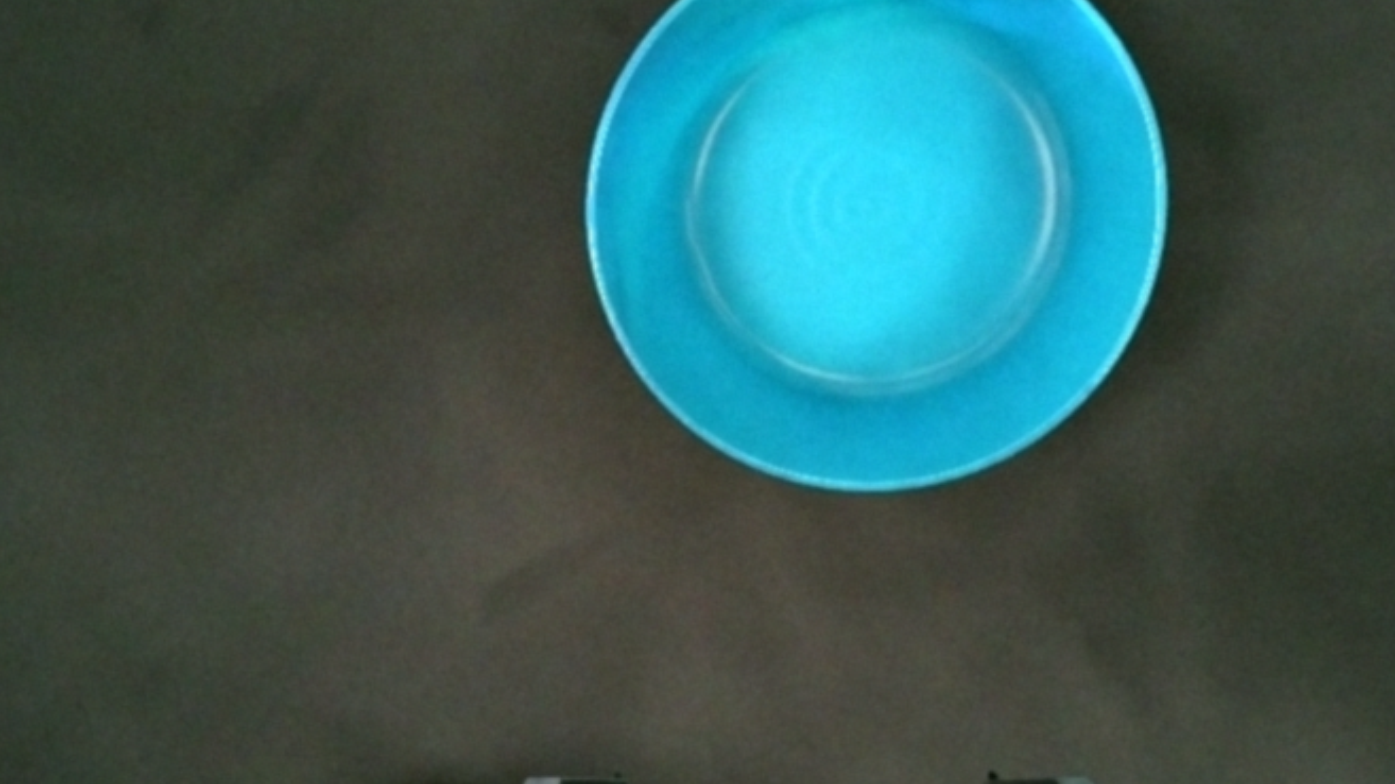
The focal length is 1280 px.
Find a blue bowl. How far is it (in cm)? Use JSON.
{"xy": [856, 281], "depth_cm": 31.0}
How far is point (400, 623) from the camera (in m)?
0.35
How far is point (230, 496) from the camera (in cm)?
35.0
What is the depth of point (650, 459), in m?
0.33
